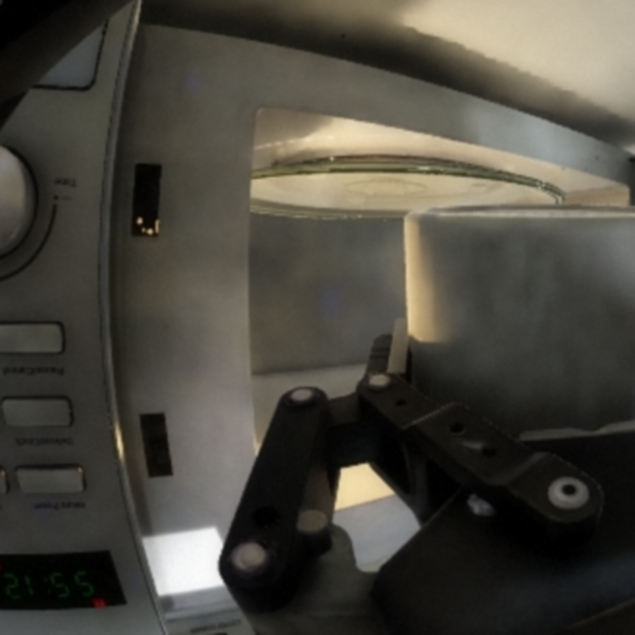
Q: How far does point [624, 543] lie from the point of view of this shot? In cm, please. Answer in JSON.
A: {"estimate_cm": 5.5}
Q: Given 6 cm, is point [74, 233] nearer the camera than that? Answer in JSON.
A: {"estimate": false}
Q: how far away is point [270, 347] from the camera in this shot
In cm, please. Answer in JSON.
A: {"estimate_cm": 46.9}
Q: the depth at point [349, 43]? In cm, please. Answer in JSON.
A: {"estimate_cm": 19.1}
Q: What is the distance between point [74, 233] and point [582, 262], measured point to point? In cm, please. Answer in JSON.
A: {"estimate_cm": 13.3}
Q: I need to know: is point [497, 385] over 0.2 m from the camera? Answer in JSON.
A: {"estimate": false}
